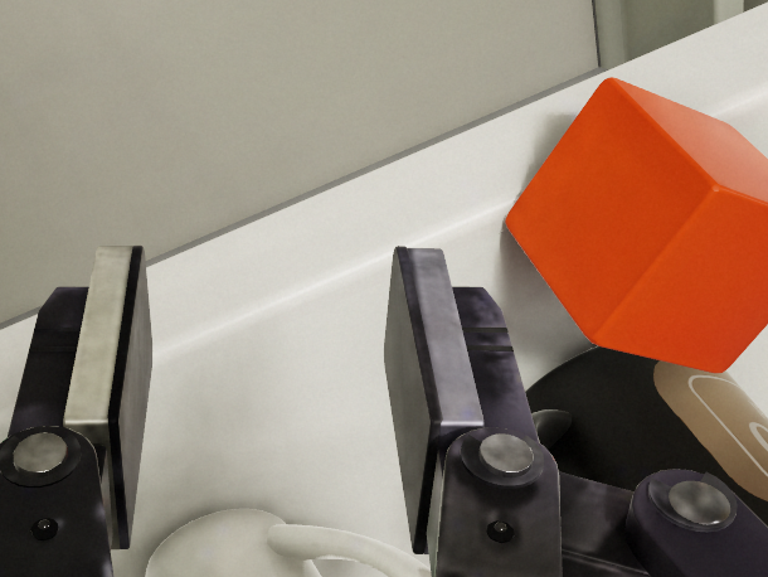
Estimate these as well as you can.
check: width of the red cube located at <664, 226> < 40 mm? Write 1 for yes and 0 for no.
0
